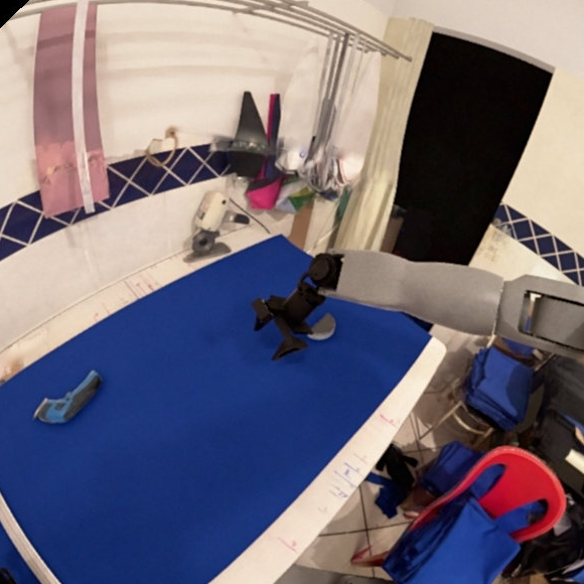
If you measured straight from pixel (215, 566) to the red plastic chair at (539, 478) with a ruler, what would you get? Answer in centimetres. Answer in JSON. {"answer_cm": 98.7}
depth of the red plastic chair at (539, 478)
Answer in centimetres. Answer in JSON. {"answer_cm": 59.6}
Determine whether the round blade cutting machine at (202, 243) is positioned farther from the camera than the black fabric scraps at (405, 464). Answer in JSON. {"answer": false}
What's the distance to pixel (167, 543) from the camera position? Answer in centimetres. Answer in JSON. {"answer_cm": 37.5}
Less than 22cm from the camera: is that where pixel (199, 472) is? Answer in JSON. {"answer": false}
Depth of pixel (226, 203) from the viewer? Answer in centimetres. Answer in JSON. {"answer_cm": 98.1}
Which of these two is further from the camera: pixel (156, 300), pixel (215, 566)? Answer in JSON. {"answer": "pixel (156, 300)"}
